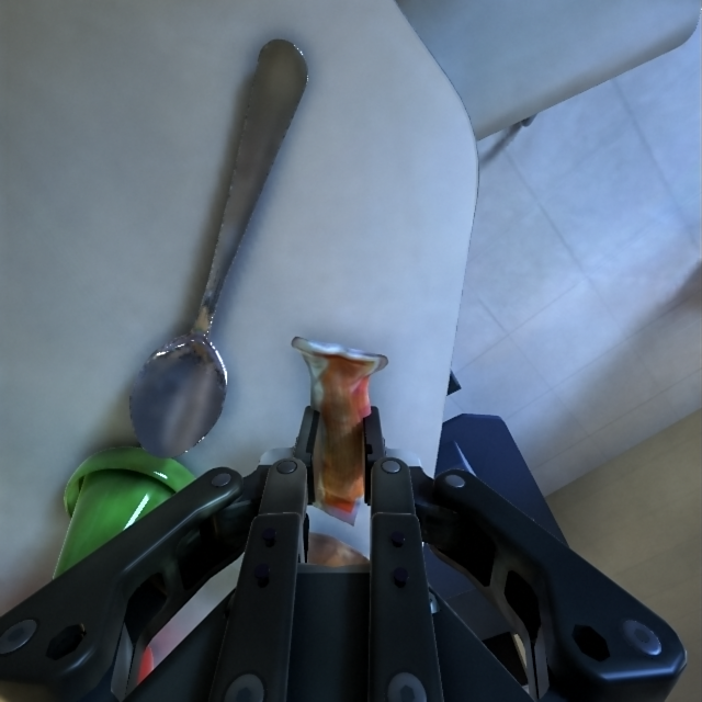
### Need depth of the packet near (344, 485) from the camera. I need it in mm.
~152 mm

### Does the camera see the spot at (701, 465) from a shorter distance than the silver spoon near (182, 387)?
no

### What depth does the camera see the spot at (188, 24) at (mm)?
~114 mm

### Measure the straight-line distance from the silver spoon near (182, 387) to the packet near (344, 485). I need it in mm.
~86 mm

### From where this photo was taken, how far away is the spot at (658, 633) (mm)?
~66 mm

